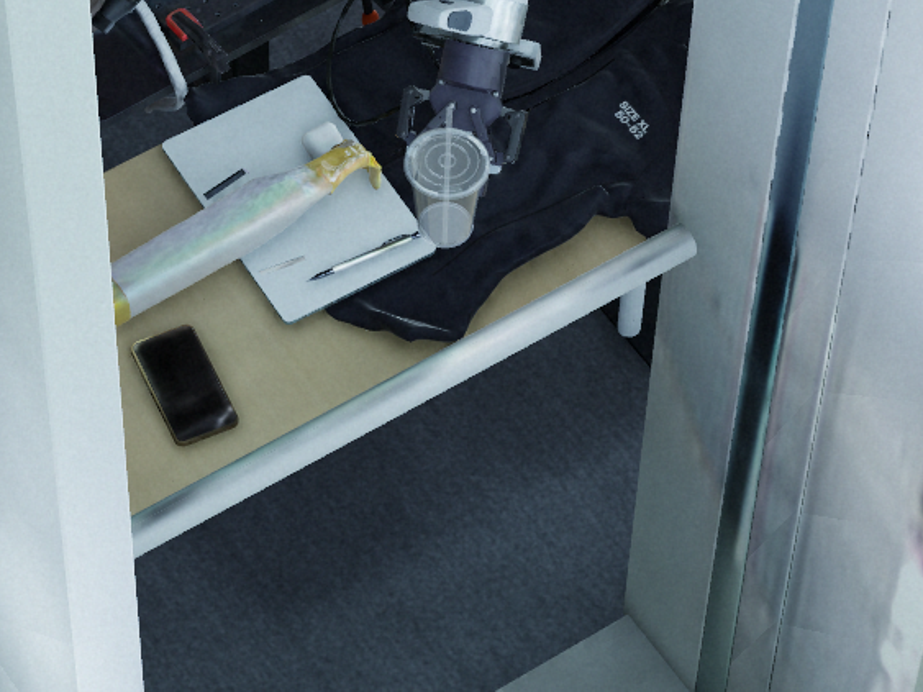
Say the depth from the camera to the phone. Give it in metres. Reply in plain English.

Roughly 4.33 meters from the viewpoint.

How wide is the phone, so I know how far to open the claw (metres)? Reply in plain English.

It measures about 0.08 meters.

